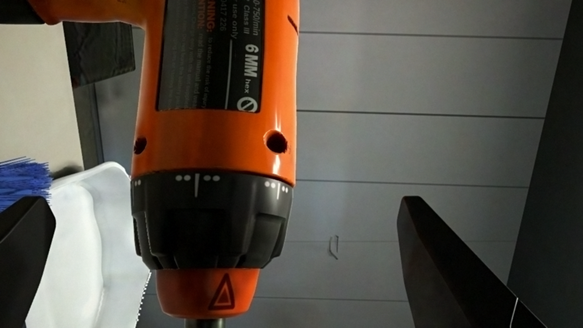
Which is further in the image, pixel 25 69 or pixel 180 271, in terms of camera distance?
pixel 25 69

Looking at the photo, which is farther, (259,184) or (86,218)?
(86,218)

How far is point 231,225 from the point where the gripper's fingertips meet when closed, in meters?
0.009

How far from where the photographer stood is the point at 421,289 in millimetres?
94

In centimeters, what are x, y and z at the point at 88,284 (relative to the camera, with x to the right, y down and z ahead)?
(-24.7, 14.7, 54.0)

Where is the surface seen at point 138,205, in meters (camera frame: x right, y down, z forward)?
(-0.043, 0.012, 0.123)

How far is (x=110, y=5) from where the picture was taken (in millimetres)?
149

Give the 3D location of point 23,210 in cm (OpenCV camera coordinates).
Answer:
(-6.0, 1.1, 9.9)

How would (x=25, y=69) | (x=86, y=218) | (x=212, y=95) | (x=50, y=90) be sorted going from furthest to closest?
(x=86, y=218) → (x=50, y=90) → (x=25, y=69) → (x=212, y=95)

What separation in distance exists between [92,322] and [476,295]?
22.87 inches

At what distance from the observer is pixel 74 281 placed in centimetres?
50.6

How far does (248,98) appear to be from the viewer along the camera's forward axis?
4.88 inches

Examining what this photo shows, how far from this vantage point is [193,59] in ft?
0.408

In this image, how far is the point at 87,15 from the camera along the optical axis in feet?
0.498

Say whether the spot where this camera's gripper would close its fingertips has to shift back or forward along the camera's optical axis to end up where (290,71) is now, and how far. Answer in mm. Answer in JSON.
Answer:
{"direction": "forward", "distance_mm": 30}

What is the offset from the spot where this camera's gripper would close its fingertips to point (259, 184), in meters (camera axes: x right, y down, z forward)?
(0.007, -0.006, 0.012)

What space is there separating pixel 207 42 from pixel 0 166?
0.963 ft

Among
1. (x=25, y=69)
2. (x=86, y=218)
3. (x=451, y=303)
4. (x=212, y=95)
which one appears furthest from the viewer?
(x=86, y=218)

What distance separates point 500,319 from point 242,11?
0.102 meters

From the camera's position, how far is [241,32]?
127 mm

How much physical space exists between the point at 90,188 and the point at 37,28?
19.0 centimetres

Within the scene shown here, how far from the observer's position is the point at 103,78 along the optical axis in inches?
54.77

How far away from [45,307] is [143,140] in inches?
15.58

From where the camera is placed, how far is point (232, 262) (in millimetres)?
121

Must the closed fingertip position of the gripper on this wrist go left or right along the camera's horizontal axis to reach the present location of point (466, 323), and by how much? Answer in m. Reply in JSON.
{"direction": "right", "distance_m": 0.046}

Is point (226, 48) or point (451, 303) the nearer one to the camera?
point (451, 303)

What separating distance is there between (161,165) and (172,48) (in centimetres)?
3.5
